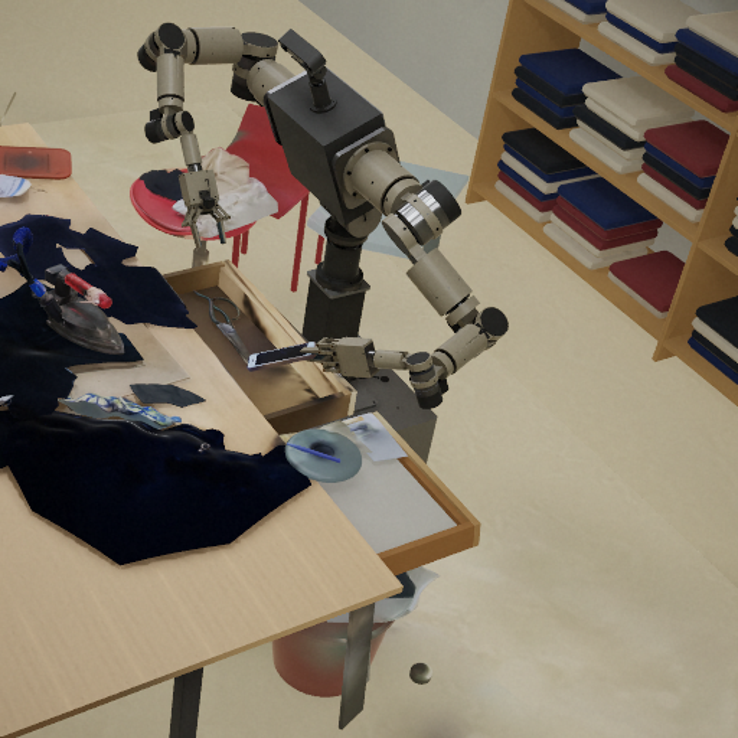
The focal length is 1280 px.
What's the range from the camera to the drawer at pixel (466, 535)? approximately 273 cm
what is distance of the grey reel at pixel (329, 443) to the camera approximately 283 cm
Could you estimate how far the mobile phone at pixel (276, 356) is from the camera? approximately 301 cm
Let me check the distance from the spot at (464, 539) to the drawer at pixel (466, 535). approximately 1 cm
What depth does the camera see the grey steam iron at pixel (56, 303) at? approximately 296 cm
